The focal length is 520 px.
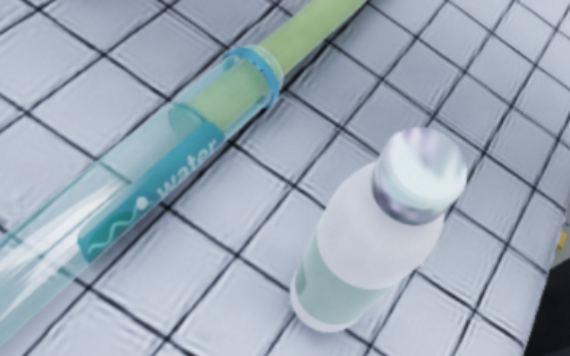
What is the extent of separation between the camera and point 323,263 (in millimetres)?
184

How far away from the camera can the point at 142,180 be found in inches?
9.46

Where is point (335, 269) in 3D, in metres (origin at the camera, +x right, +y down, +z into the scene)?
(0.018, 0.031, 0.178)

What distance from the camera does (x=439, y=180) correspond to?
138 mm

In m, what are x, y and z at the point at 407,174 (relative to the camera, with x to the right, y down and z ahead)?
(0.033, -0.001, 0.137)

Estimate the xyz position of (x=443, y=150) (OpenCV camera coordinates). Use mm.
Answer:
(45, -8, 143)

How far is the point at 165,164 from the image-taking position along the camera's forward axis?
0.809ft

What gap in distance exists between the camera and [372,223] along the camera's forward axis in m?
0.154

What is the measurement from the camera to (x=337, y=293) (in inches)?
7.52

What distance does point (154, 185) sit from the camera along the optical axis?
244mm

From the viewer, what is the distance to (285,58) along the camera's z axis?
0.294m

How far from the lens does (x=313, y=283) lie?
0.201m
